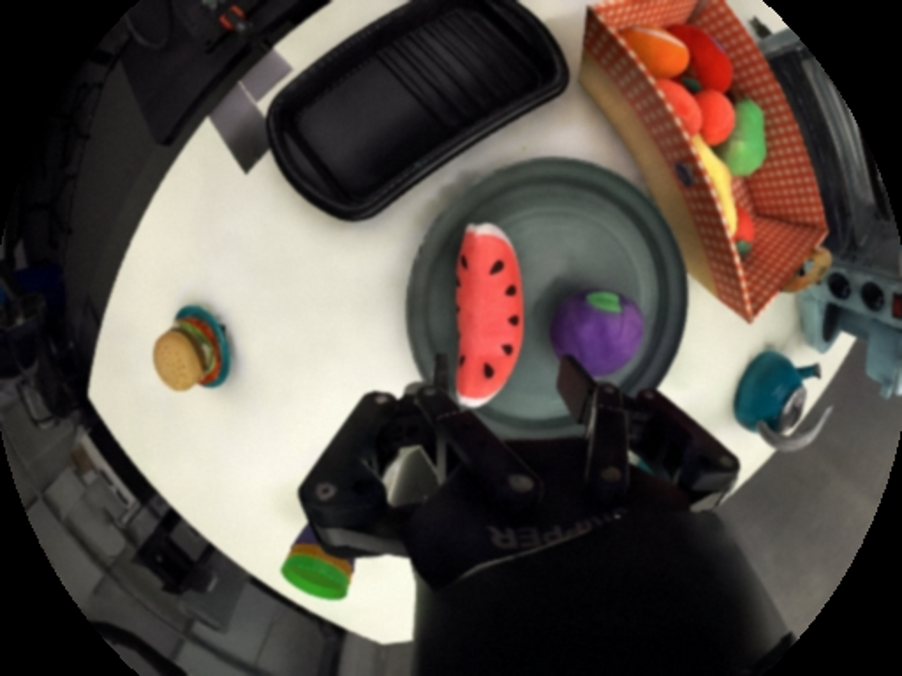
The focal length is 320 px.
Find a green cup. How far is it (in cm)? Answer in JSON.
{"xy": [316, 581], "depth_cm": 27.7}
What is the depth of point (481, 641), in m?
0.03
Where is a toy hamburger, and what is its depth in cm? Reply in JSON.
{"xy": [184, 342], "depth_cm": 23.1}
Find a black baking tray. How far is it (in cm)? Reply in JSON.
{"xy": [356, 95], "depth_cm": 21.3}
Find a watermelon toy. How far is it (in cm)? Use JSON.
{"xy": [478, 279], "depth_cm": 21.7}
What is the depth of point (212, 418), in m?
0.32
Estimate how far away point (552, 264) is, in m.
0.26
